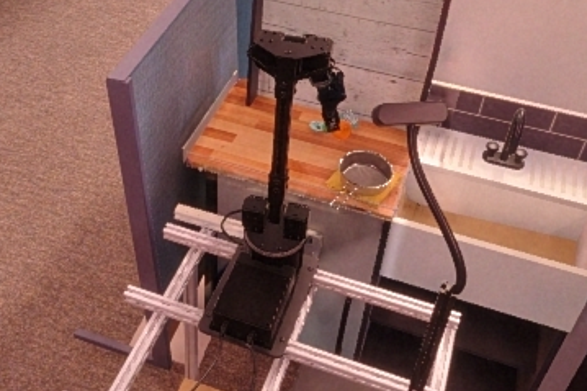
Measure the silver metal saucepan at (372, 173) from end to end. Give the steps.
Actual span ~ 9.4 cm
Opposite edges: (340, 173), (394, 173)
Span in the image = 394 - 340 = 54 px
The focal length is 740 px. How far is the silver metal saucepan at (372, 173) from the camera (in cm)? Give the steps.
Depth = focal length * actual span / span in the image = 740 * 9.4 / 54 = 128.8 cm
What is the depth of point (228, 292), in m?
1.08
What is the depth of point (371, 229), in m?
1.32
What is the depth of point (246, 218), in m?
1.09
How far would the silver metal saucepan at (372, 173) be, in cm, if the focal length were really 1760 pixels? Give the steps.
Depth = focal length * actual span / span in the image = 1760 * 9.4 / 54 = 306.4 cm
